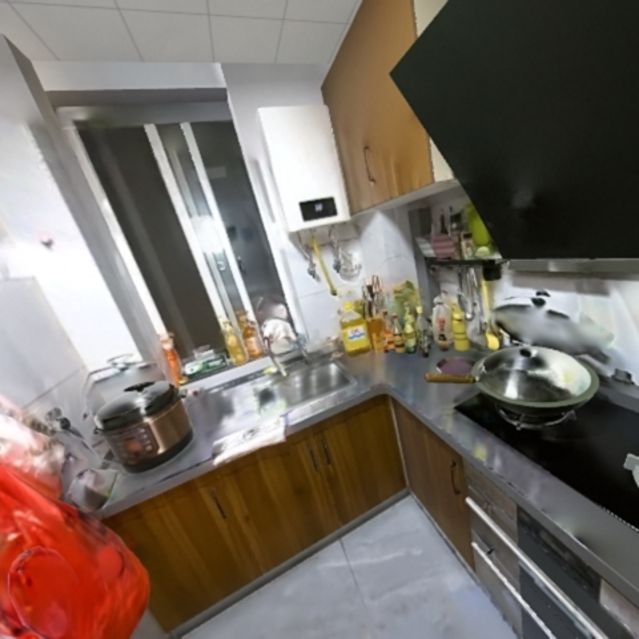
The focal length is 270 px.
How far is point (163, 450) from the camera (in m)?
1.100
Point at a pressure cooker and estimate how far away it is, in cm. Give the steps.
Position in the image: (139, 441)
Endpoints: (123, 390), (175, 455)
Size in the image = √((175 − 123)² + (455 − 390)²) = 83 px
True size ≈ 34.0 cm
Depth = focal length × true size / size in the image = 270 × 34.0 / 83 = 110.6 cm
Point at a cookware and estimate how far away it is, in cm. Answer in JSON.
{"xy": [551, 384], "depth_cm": 79.6}
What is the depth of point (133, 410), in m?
1.033
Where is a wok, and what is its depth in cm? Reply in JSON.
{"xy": [506, 402], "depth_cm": 83.2}
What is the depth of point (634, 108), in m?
0.565
